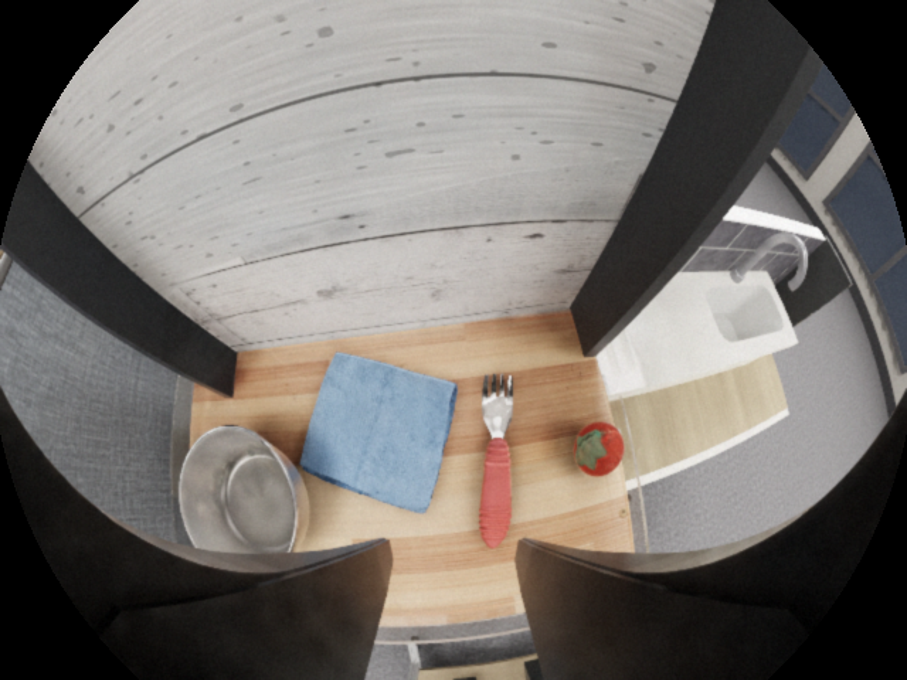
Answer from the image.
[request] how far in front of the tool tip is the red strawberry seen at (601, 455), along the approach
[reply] 10.5 centimetres
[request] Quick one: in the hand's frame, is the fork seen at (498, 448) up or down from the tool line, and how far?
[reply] 4.4 centimetres down
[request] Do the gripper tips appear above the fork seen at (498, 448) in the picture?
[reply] no
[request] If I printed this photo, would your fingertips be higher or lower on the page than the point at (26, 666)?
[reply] higher
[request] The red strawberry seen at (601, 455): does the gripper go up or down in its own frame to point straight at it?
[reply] down
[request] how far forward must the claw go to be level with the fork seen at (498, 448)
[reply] 13.2 centimetres
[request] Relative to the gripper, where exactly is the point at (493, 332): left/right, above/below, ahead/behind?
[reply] 3.5 centimetres to the right, 2.8 centimetres up and 20.1 centimetres forward
